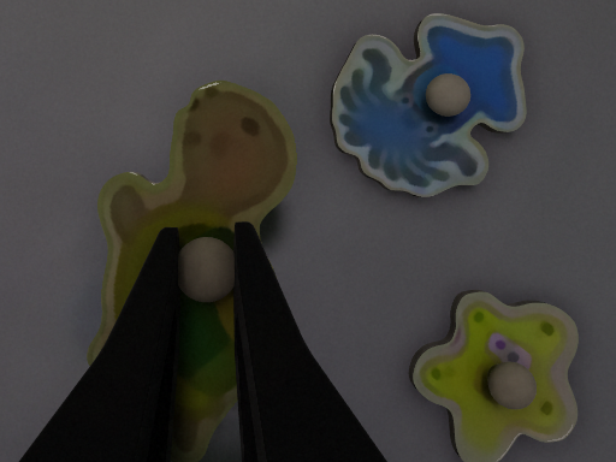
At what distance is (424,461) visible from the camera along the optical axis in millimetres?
189

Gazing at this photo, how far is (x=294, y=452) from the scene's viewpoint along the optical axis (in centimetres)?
6.5

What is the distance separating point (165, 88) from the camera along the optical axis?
6.63 inches

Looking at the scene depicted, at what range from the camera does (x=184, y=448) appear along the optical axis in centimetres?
12.3

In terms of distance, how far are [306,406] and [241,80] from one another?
12.4 centimetres

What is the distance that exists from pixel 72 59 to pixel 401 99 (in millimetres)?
105

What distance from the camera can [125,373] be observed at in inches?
2.93

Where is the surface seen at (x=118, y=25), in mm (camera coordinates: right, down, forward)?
(-61, -66, 165)

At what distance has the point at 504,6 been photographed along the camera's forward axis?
183 millimetres

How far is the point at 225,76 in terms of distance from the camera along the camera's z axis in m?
0.17

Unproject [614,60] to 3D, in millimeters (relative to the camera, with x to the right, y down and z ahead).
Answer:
(95, -56, 190)

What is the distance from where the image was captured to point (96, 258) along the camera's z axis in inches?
6.66

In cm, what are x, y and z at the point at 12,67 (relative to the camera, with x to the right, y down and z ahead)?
(-9.5, -5.2, 16.0)

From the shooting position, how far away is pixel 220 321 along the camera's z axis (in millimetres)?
121

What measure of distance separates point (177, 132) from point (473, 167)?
10.2 cm

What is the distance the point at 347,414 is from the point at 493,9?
0.510ft
